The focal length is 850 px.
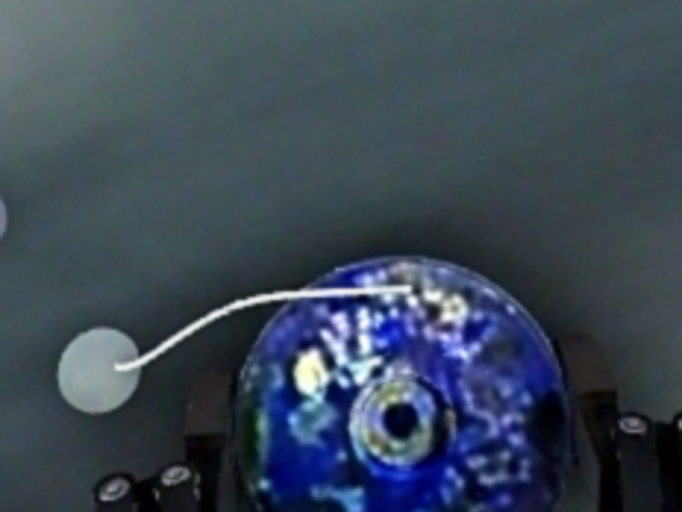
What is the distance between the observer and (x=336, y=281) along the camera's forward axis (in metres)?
0.168

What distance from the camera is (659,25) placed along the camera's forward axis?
19.6cm

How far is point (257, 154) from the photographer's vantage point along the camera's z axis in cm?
19.8

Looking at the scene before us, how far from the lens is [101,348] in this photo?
0.167m

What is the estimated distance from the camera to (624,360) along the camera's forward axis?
0.619ft

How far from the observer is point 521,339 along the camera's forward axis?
0.165 m

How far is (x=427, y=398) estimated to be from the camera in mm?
170

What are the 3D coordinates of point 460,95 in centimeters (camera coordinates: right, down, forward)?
(2.8, -3.8, 19.7)

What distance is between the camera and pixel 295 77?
199mm

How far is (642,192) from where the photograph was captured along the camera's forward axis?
0.192 m

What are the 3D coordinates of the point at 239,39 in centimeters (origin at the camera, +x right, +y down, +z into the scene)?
(-2.4, -5.2, 20.1)

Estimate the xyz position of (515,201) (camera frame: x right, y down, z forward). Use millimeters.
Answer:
(41, -13, 194)
